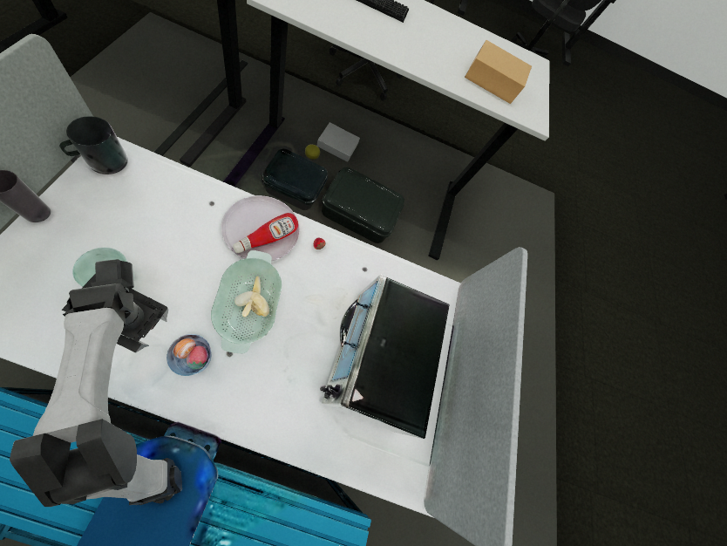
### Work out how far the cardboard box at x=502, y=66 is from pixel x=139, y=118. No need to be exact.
About 7 ft.

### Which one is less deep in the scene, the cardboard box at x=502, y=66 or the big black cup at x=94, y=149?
The big black cup.

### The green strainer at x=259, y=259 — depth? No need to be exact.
About 3 ft.

